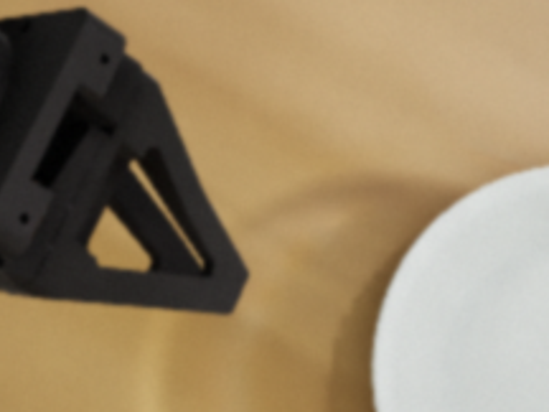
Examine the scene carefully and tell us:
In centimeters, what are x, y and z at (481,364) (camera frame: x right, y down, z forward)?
(7.2, 5.5, 53.2)

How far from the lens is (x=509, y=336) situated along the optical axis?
535 mm

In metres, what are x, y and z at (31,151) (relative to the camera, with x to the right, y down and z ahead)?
(-0.058, -0.013, 0.375)

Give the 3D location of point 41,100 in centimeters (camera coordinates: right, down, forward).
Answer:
(-5.6, -2.6, 37.8)

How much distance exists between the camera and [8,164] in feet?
1.226

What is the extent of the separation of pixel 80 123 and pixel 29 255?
0.039m

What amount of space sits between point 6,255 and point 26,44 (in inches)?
2.36

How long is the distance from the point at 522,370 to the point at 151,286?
0.159 m

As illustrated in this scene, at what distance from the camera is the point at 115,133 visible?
40.8 cm

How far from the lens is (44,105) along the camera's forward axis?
14.82 inches

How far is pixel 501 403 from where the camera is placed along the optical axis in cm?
52.7

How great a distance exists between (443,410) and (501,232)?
0.222 feet

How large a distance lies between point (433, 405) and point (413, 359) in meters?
0.017

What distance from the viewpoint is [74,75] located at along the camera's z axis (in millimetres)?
381

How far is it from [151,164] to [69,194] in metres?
0.037

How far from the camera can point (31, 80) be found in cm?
38.8

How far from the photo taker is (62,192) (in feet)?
1.311

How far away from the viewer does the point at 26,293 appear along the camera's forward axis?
40.0 centimetres
